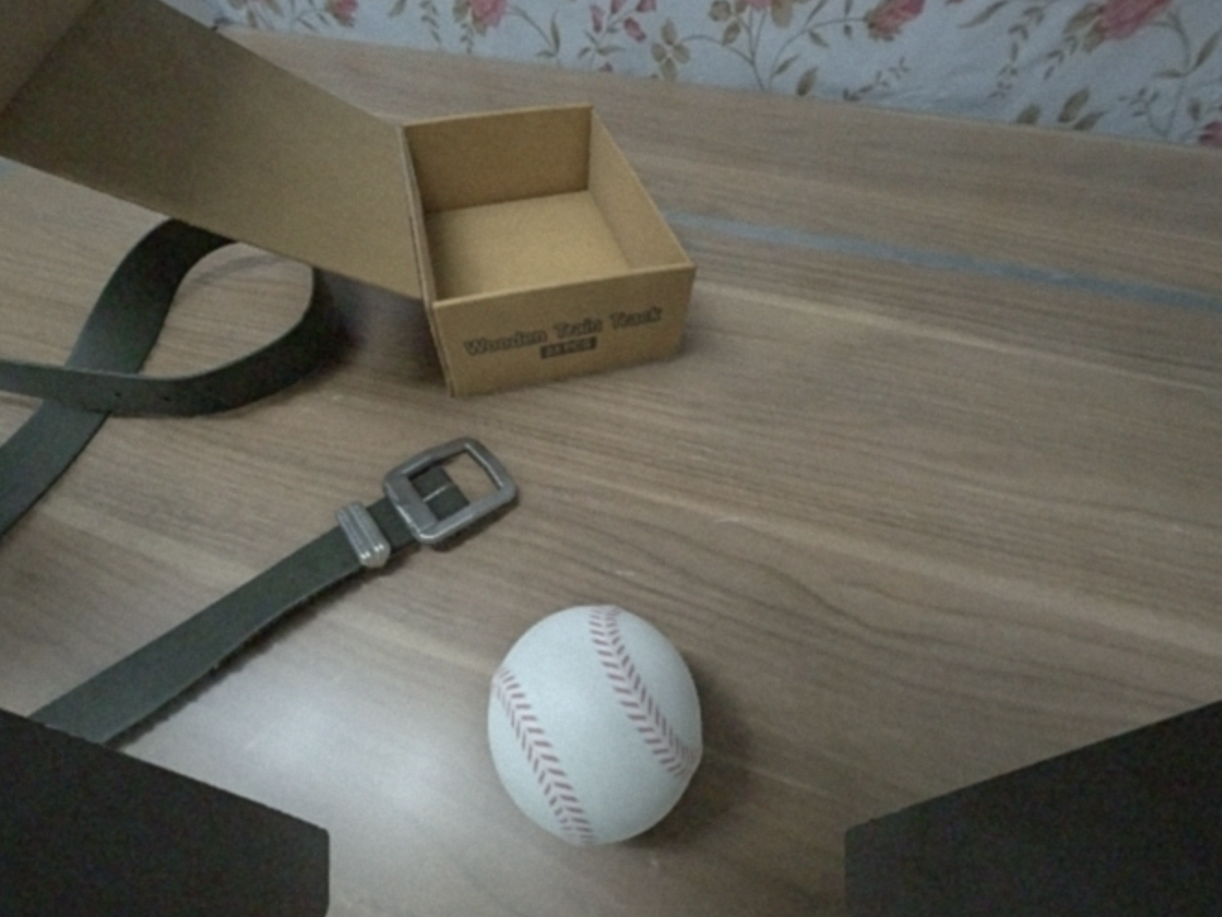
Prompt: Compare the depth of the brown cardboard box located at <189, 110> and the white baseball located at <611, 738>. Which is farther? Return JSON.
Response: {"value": "brown cardboard box"}

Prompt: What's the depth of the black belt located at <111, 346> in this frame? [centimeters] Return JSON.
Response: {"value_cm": 30.0}

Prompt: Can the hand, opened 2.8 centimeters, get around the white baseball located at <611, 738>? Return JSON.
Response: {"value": false}

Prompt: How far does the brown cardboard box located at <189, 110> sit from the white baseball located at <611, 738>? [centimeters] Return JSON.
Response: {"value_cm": 31.2}

